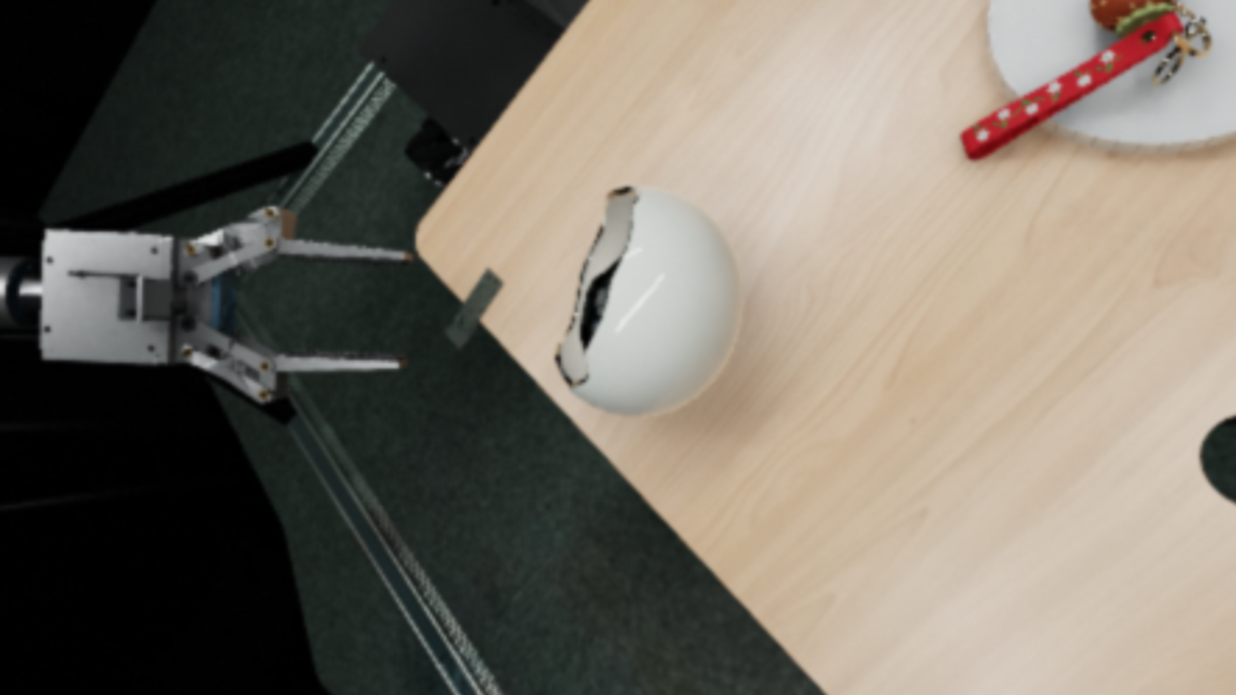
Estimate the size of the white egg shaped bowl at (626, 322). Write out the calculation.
Real span ≈ 12.8 cm
Edge pixels: (623, 415), (691, 203)
Apparent span = sqrt((691 - 623)^2 + (415 - 203)^2) = 223 px
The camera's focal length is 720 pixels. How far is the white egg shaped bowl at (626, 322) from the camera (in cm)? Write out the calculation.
Depth = focal length * real span / apparent span = 720 * 12.8 / 223 = 41.3 cm
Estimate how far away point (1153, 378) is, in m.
0.383
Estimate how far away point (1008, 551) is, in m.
0.400
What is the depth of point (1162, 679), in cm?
36.4
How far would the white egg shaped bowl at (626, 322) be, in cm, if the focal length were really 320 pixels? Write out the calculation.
Depth = focal length * real span / apparent span = 320 * 12.8 / 223 = 18.4 cm
